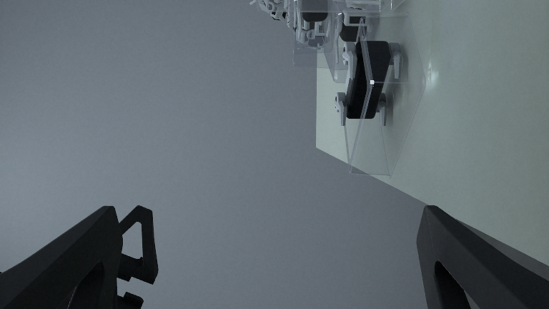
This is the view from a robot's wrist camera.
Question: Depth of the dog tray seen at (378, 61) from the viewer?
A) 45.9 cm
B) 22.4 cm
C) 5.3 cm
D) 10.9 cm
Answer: A) 45.9 cm

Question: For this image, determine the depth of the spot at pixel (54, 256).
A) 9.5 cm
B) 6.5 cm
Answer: A) 9.5 cm

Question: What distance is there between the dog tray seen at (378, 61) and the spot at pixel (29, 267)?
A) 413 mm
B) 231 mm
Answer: A) 413 mm

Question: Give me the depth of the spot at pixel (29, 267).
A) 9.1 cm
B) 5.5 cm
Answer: A) 9.1 cm

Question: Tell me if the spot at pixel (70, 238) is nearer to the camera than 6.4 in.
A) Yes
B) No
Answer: A) Yes

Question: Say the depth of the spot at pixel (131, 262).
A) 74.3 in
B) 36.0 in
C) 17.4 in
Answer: C) 17.4 in

